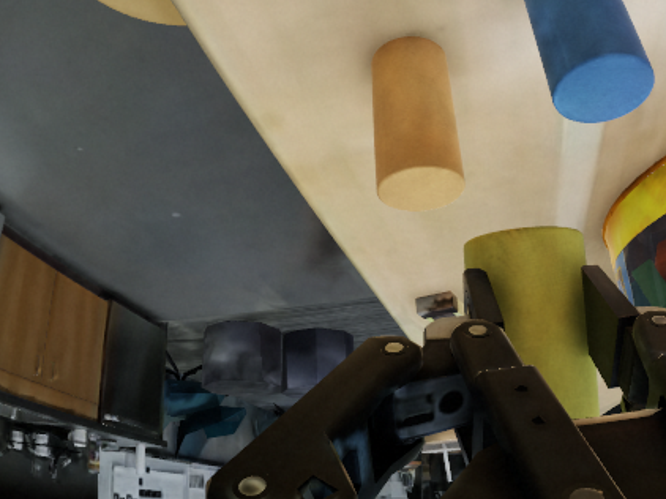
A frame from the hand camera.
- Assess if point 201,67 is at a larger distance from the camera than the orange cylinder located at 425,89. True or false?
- true
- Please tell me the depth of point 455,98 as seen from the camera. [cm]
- Roughly 29.1 cm from the viewpoint.
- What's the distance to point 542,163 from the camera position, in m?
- Roughly 0.349 m from the viewpoint.
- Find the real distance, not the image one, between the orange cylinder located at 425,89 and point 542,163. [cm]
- 15.2 cm
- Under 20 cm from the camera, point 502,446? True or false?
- true
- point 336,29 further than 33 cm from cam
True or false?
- false
